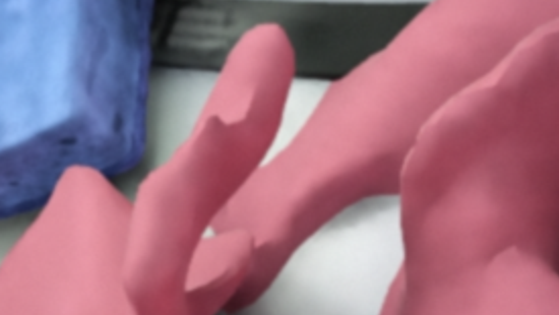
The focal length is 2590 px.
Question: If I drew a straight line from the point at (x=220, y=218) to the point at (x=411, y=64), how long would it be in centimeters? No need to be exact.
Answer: 4 centimetres

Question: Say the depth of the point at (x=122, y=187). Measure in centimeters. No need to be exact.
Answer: 36 centimetres

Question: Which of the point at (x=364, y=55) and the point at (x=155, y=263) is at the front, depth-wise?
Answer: The point at (x=155, y=263)

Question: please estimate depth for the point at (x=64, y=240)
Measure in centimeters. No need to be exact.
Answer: 34 centimetres

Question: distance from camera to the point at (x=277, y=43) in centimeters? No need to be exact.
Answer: 30 centimetres

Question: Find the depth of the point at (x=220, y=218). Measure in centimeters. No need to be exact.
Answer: 35 centimetres

